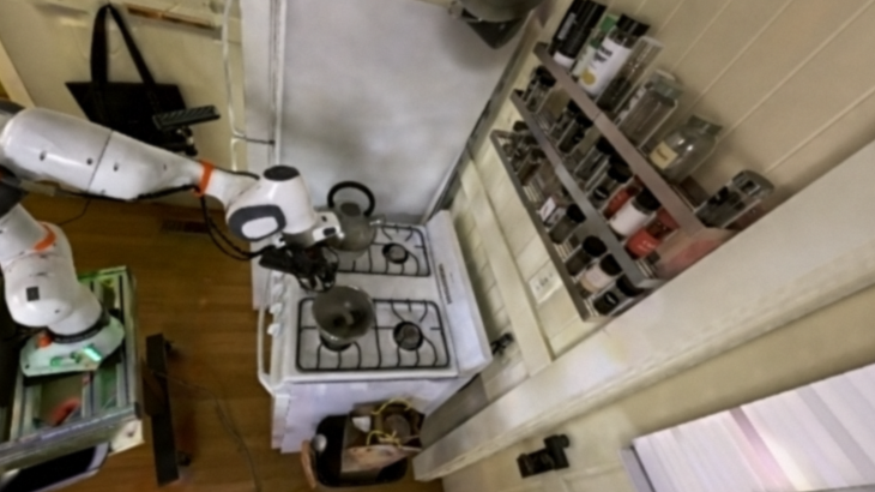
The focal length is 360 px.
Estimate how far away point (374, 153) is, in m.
1.26
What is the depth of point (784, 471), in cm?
54.2
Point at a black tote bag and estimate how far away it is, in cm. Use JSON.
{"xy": [128, 100], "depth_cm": 175.2}
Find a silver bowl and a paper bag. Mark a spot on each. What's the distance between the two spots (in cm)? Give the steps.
Silver bowl: at (321, 303), depth ≈ 105.2 cm
Paper bag: at (374, 441), depth ≈ 112.1 cm
Offset across the image ≈ 46.1 cm
Depth offset = 112.1 − 105.2 = 6.9 cm
Total distance = √(offset across the image² + depth offset²) = √(46.1² + 6.9²) = 46.6 cm
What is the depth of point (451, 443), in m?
1.36
